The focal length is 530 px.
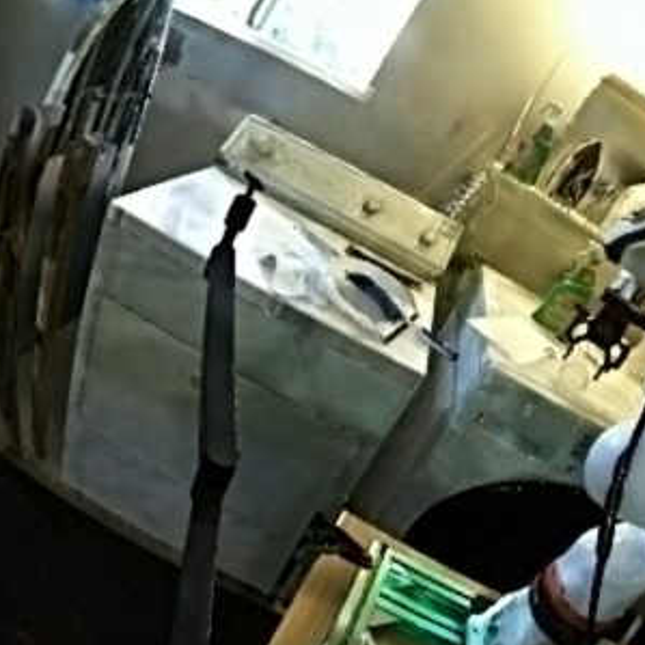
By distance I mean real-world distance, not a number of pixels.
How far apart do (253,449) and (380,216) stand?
718 mm

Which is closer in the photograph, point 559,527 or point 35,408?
point 559,527

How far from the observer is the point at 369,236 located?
1.438 meters

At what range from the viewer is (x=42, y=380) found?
1224mm

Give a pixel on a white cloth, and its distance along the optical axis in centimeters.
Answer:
(520,348), 109.6 centimeters

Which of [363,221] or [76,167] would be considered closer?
[76,167]

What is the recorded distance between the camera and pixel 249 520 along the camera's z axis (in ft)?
4.204

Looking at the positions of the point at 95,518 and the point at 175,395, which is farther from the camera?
the point at 95,518

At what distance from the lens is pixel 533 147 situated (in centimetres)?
139.9

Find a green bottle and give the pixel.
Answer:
[583, 283]

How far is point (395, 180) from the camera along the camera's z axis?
1.804 meters

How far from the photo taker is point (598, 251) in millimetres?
1198

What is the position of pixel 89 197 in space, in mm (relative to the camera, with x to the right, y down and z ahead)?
(-757, -375, 1548)

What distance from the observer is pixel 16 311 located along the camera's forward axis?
1099 millimetres

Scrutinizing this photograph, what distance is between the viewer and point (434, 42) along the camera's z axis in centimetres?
158.0

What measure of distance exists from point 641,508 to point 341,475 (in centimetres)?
78.1

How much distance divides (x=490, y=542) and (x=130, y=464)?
0.910 metres

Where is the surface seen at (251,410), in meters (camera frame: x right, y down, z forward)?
(-0.157, 0.188, 1.127)

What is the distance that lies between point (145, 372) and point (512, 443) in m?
0.808
